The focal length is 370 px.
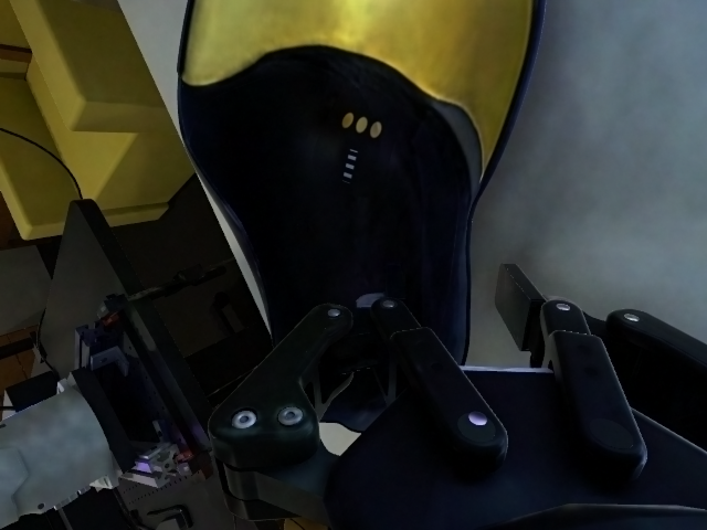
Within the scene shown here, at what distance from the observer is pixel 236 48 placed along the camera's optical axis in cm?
18.6

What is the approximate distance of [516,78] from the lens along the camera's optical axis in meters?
0.122

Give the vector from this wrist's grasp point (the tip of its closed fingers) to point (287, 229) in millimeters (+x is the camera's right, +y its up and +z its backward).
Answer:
(-89, 32, -83)

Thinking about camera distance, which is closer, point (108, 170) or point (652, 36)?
point (652, 36)

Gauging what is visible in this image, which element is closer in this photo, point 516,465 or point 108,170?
point 516,465

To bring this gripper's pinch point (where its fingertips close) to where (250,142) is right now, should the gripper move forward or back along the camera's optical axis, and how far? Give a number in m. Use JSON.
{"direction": "forward", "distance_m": 0.080}

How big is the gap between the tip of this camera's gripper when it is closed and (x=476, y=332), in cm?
4.3

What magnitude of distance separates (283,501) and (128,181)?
1.579m

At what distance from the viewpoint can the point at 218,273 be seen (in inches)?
27.22

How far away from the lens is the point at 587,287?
15.9 cm

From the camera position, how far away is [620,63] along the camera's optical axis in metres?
0.135

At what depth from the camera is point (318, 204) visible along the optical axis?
0.231 metres

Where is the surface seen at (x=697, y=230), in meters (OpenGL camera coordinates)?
(0.126, 0.013, -0.134)

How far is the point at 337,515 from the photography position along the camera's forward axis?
0.066m

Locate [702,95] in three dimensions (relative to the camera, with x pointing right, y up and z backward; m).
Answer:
(0.119, 0.058, -0.125)

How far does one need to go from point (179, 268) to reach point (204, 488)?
5.091 ft

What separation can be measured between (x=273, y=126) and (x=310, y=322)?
0.166m

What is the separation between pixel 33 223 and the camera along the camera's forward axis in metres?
1.339

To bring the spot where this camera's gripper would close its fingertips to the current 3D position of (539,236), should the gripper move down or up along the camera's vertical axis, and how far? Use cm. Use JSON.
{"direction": "up", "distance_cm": 2.0}

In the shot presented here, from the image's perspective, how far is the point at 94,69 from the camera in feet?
2.914

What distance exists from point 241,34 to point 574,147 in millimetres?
165

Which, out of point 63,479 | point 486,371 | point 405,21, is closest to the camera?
point 486,371

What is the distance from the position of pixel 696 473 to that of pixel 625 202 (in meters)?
0.107

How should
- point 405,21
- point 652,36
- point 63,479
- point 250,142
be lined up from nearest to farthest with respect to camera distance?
point 652,36 < point 405,21 < point 250,142 < point 63,479

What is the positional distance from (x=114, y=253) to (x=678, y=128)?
628 millimetres

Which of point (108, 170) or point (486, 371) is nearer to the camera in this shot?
point (486, 371)

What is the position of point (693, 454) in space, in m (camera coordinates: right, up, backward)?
(0.068, -0.038, -0.073)
